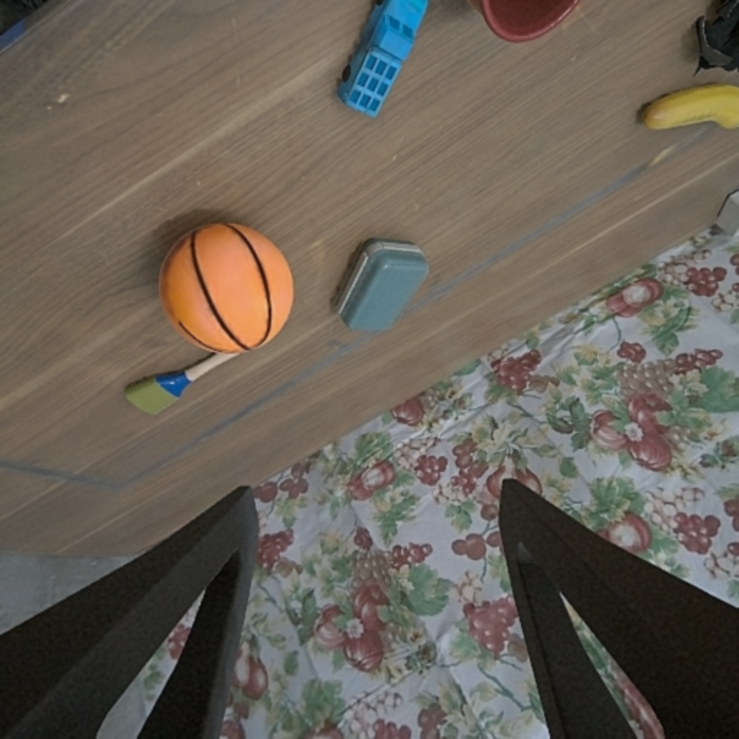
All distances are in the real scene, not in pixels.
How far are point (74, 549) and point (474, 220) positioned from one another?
34.97 inches

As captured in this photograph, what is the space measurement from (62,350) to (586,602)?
1.768ft

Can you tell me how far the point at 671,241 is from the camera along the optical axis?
83.0 cm

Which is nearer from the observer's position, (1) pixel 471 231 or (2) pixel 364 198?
(2) pixel 364 198

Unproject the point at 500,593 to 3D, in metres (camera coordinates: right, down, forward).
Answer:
(0.213, 0.365, 0.750)

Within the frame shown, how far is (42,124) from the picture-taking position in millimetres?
317

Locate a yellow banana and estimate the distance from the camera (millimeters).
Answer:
(725, 101), 534 millimeters

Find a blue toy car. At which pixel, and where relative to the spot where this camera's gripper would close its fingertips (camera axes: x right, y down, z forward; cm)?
(374,51), offset (0.2, -27.0, 23.1)

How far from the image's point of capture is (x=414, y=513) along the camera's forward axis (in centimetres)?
82.5

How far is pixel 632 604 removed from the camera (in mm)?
57

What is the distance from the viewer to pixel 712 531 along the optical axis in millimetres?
686

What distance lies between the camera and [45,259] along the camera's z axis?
0.39 meters

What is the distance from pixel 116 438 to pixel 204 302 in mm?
369

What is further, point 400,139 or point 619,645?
point 400,139

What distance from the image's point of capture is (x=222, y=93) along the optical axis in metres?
0.35

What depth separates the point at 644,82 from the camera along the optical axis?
1.658ft

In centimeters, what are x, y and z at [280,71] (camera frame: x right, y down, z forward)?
(-6.7, -22.6, 35.0)

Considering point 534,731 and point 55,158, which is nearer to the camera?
point 55,158

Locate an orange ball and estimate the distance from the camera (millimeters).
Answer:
[217,289], 366 millimeters

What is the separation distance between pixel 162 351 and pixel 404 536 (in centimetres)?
51.3

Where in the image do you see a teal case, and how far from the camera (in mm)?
(384, 300), 544 mm
